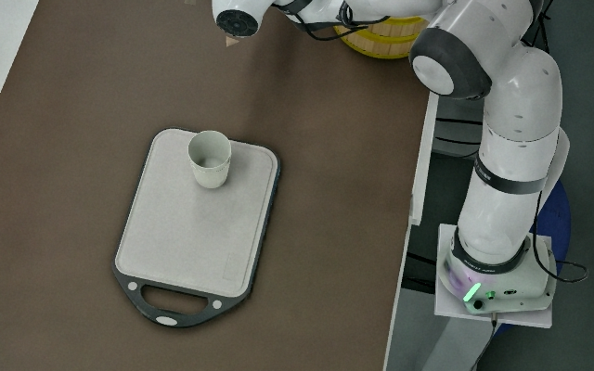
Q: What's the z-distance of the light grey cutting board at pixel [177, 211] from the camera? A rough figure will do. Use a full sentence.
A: Seen from the camera, the light grey cutting board at pixel [177, 211] lies at a depth of 1.8 m.
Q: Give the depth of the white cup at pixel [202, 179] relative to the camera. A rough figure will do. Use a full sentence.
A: In this image, the depth of the white cup at pixel [202, 179] is roughly 1.8 m.
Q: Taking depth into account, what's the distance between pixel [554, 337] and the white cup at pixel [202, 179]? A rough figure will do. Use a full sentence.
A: The real-world distance between pixel [554, 337] and the white cup at pixel [202, 179] is approximately 1.2 m.
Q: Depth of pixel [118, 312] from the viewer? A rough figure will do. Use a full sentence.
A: Pixel [118, 312] appears at a camera distance of 1.8 m.
